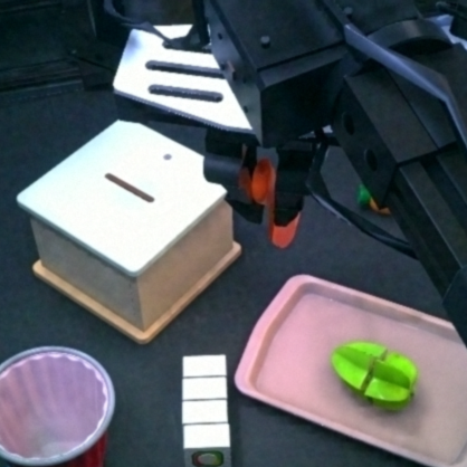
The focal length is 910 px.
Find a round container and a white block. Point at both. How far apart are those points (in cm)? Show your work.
Round container: pixel (54, 388), depth ≈ 73.8 cm
White block: pixel (211, 415), depth ≈ 75.1 cm
Gap across the image ≈ 12.9 cm
Depth gap = 75.1 − 73.8 = 1.3 cm
Distance = √(gap across the image² + depth gap²) = √(12.9² + 1.3²) = 13.0 cm
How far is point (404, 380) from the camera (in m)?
0.762
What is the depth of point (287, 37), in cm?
28.6
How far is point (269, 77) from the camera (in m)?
0.282
